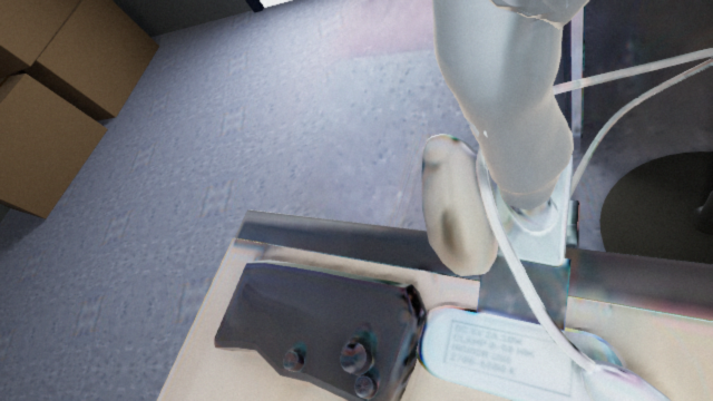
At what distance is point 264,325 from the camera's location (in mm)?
198

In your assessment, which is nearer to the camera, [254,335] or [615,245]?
[254,335]

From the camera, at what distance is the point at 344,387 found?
6.53 inches

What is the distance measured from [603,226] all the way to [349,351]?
842mm

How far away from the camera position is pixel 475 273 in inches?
5.39

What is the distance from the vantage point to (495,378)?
0.152 m

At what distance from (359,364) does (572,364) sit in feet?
0.257

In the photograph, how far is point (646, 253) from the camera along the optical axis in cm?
75.9

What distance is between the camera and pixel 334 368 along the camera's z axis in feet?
0.563

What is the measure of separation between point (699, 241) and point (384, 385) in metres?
0.832

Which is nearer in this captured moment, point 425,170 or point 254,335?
point 425,170

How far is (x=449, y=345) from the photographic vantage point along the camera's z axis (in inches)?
6.47

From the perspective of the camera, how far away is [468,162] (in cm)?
13.9

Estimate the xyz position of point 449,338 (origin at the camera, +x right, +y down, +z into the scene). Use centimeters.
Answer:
(3.9, 5.7, 16.6)

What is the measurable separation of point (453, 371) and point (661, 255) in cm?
79.2

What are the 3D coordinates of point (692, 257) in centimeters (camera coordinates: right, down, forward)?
(60.7, 10.4, 72.0)

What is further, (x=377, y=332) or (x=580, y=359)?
(x=377, y=332)
